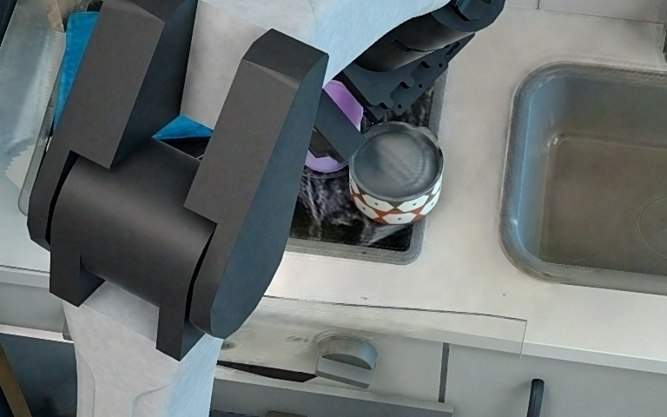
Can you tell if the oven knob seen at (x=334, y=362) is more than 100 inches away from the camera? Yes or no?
no
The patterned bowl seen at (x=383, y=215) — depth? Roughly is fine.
About 42 inches.
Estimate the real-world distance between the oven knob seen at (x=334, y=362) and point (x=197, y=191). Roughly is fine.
Around 19 inches.
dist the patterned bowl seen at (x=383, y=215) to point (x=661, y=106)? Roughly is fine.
About 9 inches apart.
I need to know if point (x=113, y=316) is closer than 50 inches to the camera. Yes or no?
yes
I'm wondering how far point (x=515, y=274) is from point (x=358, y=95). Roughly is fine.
Roughly 7 inches in a straight line.
